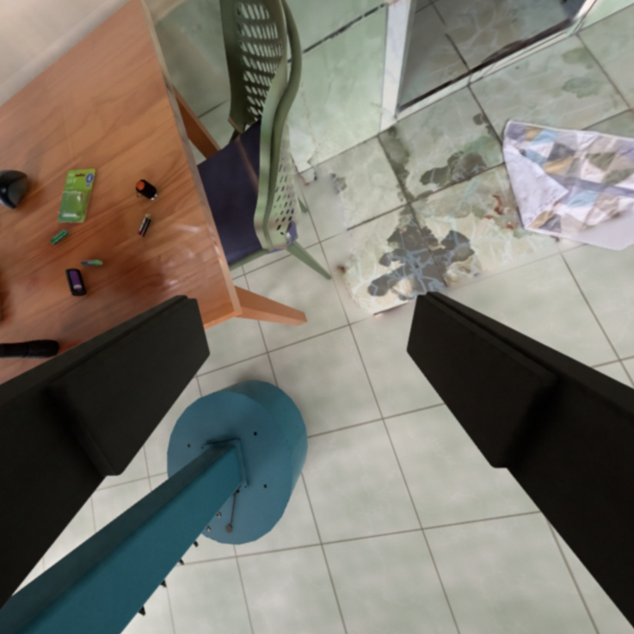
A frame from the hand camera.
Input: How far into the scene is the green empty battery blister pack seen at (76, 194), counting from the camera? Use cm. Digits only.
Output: 42.5
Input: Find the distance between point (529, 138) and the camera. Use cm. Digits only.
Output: 93.4
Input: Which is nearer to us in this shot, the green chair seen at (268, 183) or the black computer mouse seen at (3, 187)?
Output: green chair
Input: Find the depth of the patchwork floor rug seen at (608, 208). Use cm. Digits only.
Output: 86.5
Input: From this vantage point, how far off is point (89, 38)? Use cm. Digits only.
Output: 48.1
